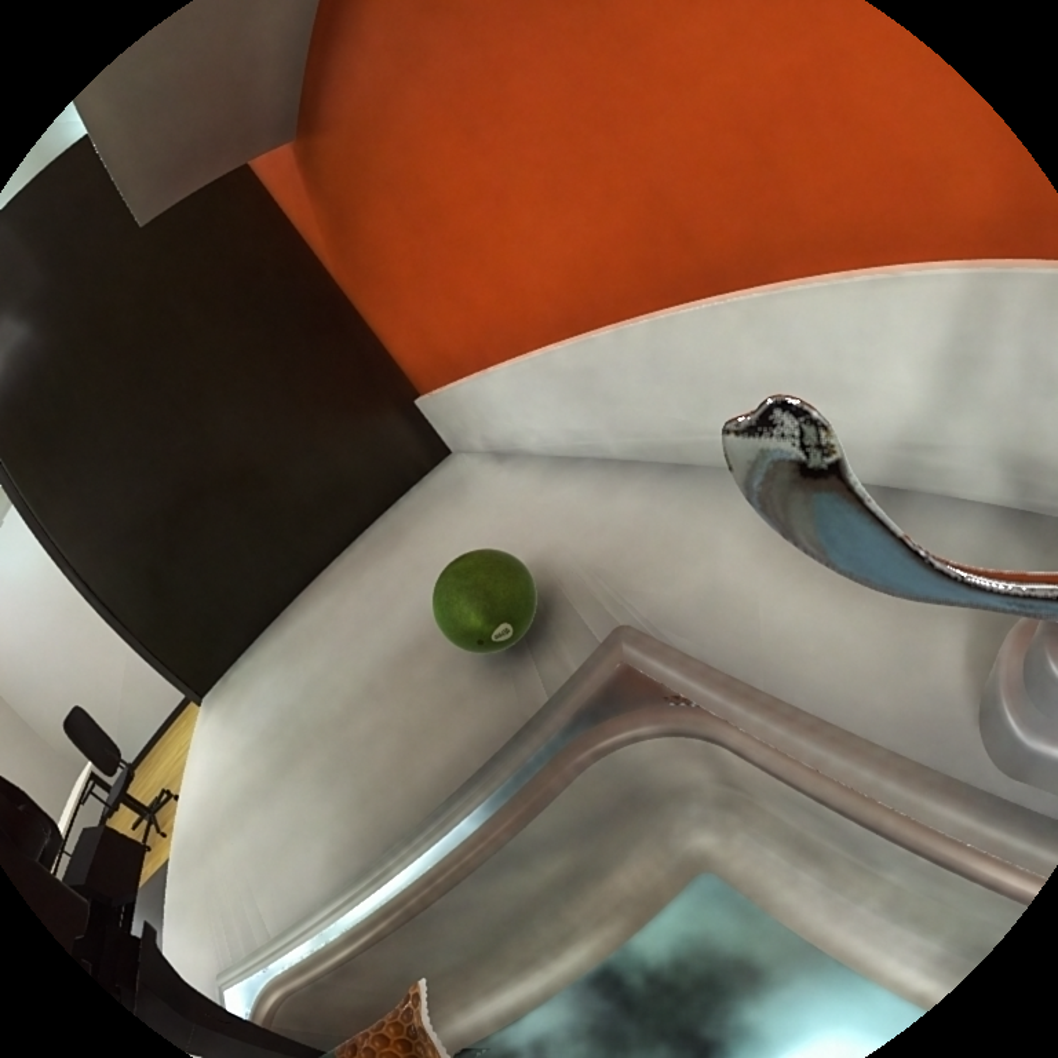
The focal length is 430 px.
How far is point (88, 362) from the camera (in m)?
0.36
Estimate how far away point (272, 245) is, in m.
0.47
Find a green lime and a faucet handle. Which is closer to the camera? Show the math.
Green lime: pixel (500, 593), depth ≈ 21.3 cm
Faucet handle: pixel (827, 524), depth ≈ 8.1 cm
Depths: 8.1 < 21.3
Closer to the camera: faucet handle
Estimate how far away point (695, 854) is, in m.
0.18
